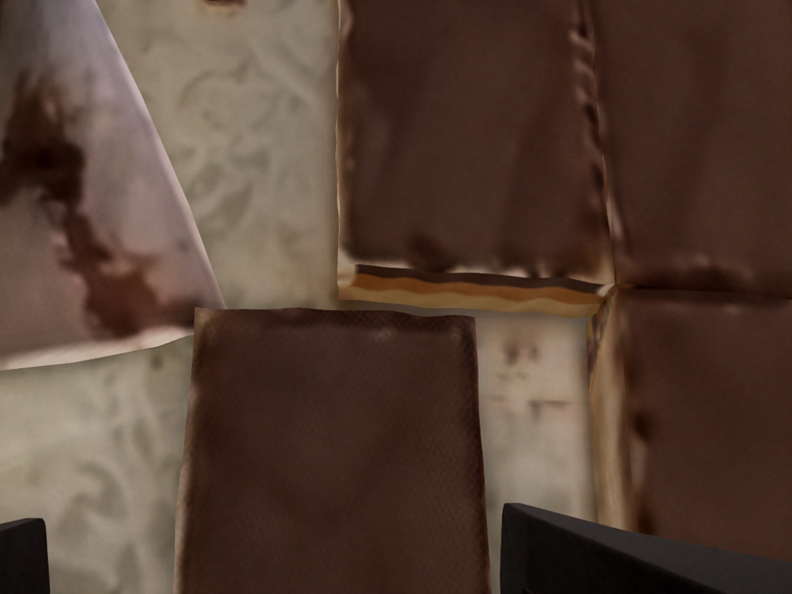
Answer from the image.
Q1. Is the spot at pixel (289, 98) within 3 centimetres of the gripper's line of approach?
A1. No

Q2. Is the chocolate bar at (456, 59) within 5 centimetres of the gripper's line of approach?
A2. No

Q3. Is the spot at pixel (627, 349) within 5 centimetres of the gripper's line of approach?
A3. No

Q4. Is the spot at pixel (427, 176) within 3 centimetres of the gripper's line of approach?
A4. No

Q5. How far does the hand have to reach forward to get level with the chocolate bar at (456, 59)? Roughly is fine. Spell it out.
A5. Seven centimetres

